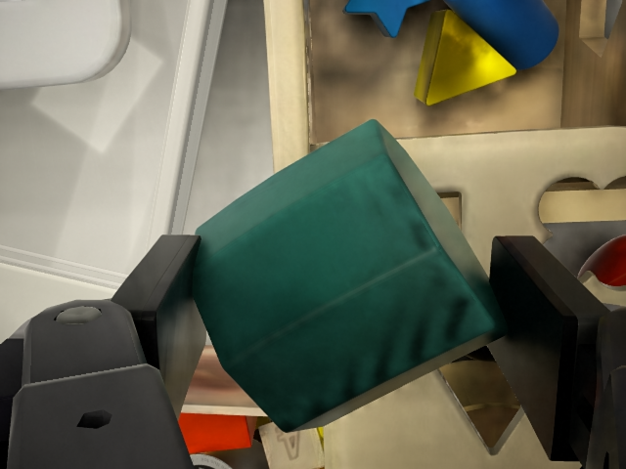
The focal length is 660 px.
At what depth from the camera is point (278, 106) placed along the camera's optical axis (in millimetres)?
185

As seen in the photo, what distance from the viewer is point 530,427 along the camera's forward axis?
22.9 centimetres

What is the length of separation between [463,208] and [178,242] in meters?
0.12

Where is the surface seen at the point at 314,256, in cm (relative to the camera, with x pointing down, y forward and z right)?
(0.3, 10.2, 0.0)

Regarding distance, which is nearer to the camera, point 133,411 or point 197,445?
point 133,411

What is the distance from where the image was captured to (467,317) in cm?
9.9

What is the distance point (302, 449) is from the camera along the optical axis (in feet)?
1.12

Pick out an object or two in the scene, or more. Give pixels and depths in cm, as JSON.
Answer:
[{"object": "green block", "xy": [341, 296], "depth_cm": 9.9}, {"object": "yellow block", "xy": [454, 68], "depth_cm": 27.5}]

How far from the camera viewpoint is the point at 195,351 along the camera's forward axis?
4.48 inches

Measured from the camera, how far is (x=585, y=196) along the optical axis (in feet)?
0.69

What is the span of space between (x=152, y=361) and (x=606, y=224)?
0.31 m

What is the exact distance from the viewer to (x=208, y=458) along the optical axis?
32.5 centimetres

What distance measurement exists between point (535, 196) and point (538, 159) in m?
0.01

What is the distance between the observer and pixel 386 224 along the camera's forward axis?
9.8cm

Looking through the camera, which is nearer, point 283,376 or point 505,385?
point 283,376

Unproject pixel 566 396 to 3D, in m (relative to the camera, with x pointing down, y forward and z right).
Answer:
(0.021, 0.087, 0.033)

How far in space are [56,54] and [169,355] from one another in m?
0.13

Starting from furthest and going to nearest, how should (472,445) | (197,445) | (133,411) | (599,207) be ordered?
1. (197,445)
2. (472,445)
3. (599,207)
4. (133,411)
